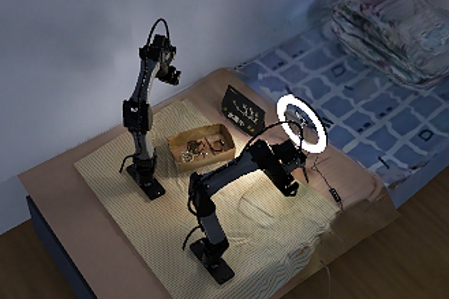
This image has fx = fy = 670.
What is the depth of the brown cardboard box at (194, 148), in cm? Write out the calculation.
True size ≈ 26.1 cm
Opposite edges: (172, 155), (233, 138)
Size in the image = √((233 - 172)² + (155 - 138)²) = 63 px
Distance from the camera = focal length × true size / size in the image = 670 × 26.1 / 63 = 277.6 cm
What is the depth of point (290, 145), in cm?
218.3
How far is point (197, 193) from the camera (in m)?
2.093
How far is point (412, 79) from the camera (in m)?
3.216
